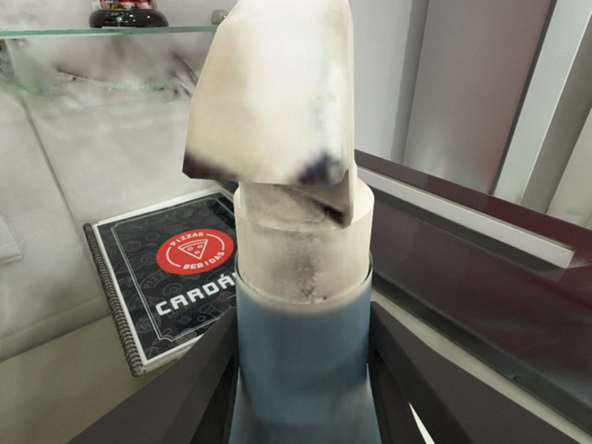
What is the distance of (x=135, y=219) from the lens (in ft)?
1.76

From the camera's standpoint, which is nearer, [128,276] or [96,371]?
[128,276]

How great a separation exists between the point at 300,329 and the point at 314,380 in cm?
1.8

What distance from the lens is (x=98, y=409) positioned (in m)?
0.46

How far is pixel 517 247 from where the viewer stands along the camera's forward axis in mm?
375

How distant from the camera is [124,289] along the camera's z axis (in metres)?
0.40

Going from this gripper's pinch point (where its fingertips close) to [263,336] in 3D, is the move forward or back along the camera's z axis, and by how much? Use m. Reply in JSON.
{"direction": "back", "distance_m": 0.031}

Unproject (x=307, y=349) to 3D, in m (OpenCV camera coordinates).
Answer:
(0.003, 0.030, 0.079)

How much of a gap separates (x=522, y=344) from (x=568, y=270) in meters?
0.13

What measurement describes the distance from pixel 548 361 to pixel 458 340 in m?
0.06

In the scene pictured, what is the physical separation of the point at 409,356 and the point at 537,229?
0.42m

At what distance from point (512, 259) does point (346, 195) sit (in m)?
0.37

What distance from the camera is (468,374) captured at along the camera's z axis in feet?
0.21

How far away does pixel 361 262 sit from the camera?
0.08m

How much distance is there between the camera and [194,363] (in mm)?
75

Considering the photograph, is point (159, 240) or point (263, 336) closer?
point (263, 336)

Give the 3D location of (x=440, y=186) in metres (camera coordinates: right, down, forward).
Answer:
(0.217, -0.053, 0.510)

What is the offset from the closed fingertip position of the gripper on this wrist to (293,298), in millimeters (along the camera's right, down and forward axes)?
(-3, -16, -39)

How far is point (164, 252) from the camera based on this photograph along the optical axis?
1.514ft

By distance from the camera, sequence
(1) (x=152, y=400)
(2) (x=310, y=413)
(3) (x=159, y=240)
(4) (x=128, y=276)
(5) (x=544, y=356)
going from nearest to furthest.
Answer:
(1) (x=152, y=400), (2) (x=310, y=413), (5) (x=544, y=356), (4) (x=128, y=276), (3) (x=159, y=240)

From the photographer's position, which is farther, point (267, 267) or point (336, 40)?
point (267, 267)

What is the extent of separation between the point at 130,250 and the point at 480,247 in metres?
0.44

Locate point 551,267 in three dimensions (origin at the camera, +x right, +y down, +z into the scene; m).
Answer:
(0.259, 0.047, 0.345)

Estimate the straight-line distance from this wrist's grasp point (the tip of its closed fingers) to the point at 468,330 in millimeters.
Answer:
223

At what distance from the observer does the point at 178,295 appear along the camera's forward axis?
0.39 meters

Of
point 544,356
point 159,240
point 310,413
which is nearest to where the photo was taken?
point 310,413

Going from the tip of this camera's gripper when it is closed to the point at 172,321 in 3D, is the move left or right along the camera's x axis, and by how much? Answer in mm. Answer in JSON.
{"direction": "left", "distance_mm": 131}
